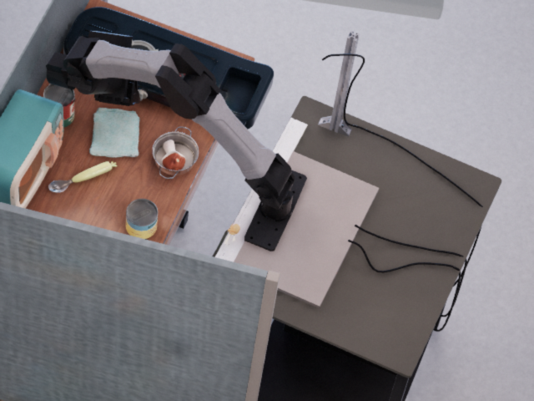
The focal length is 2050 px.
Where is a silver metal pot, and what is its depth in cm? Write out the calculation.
Location: (188, 143)
Edges: (166, 133), (185, 173)
Span in the image = sqrt((185 - 166)^2 + (173 - 133)^2) = 44 px
Physical span ≈ 9.9 cm
Depth = focal length * physical span / span in the image = 2050 * 9.9 / 44 = 461.2 cm
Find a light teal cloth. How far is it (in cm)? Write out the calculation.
Location: (123, 137)
Edges: (93, 131), (139, 134)
Span in the image = sqrt((139 - 93)^2 + (134 - 131)^2) = 46 px
Physical span ≈ 9.7 cm
Depth = focal length * physical span / span in the image = 2050 * 9.7 / 46 = 432.3 cm
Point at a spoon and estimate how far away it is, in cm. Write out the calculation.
Location: (59, 184)
Edges: (49, 189), (115, 164)
Span in the image = sqrt((115 - 49)^2 + (189 - 164)^2) = 71 px
Physical span ≈ 15.2 cm
Depth = focal length * physical span / span in the image = 2050 * 15.2 / 71 = 438.9 cm
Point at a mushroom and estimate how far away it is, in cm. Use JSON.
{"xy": [173, 160], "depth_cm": 432.0}
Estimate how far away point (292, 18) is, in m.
5.480
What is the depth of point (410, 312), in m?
4.238
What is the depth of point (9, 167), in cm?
415.4
